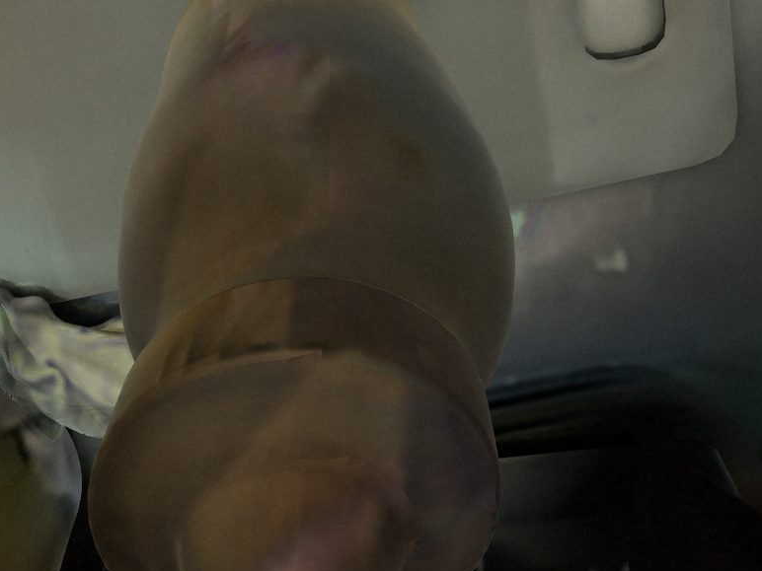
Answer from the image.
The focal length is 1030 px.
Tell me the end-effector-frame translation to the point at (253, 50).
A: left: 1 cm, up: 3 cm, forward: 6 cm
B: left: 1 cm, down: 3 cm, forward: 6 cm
A
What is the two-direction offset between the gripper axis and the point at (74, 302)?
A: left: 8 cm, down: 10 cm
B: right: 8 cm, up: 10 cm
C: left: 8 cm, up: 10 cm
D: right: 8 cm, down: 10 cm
A
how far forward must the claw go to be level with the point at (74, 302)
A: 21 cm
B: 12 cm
A
